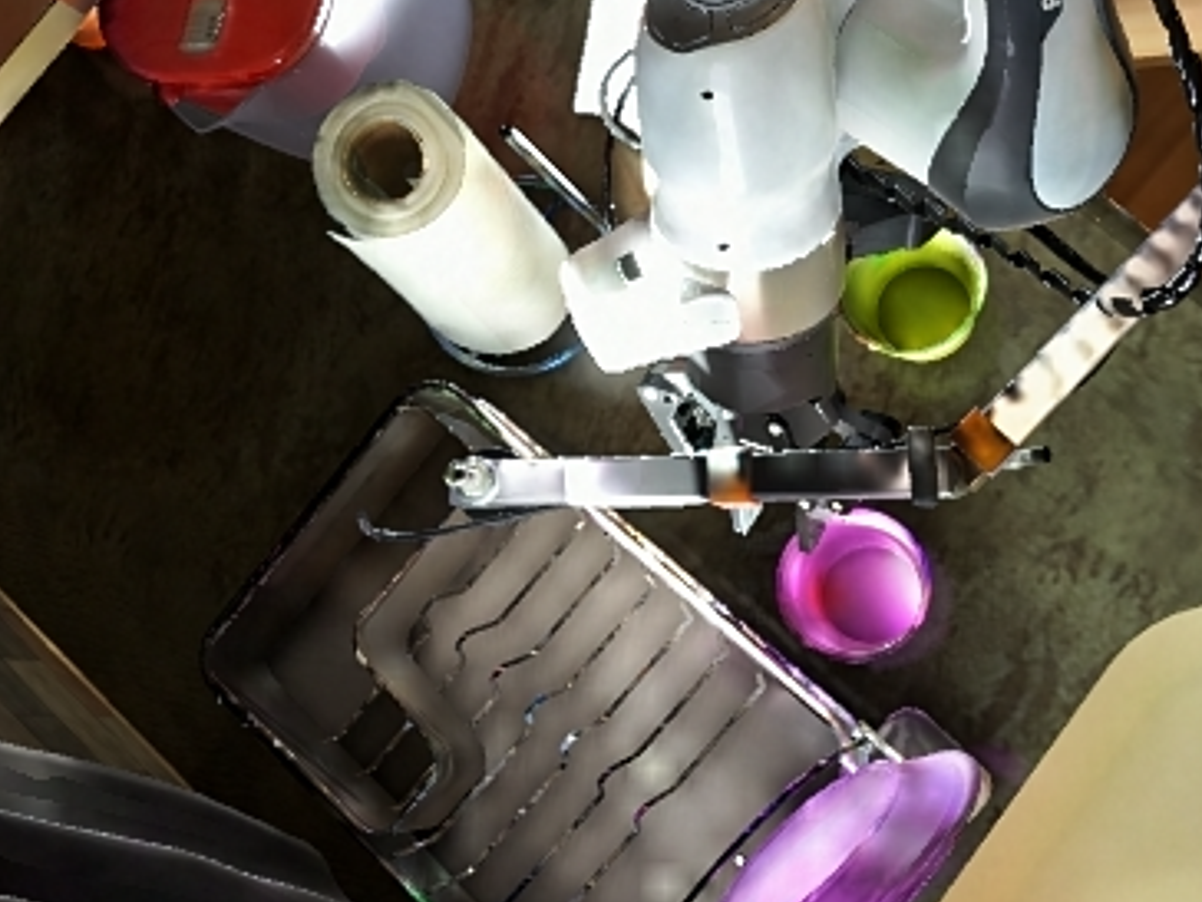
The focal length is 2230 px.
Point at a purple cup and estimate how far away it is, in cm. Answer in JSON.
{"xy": [840, 616], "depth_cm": 129.1}
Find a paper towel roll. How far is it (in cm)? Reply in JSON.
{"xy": [454, 256], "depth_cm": 114.5}
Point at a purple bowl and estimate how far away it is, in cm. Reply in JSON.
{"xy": [784, 883], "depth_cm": 106.6}
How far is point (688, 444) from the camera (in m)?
1.158
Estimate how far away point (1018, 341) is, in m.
1.290
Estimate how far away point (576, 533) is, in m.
1.294
